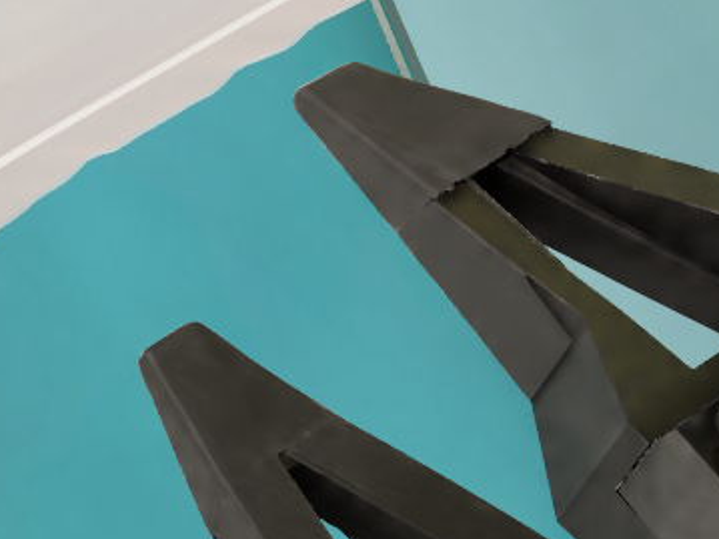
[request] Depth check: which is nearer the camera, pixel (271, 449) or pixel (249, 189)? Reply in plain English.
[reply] Going with pixel (271, 449).
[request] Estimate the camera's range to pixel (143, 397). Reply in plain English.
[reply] It's 1180 mm away.
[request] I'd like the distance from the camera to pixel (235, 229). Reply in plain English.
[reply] 1207 mm or so.
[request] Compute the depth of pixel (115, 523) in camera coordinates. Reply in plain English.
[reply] About 1169 mm from the camera.
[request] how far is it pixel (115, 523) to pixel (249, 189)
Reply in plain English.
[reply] Somewhere around 99 mm.
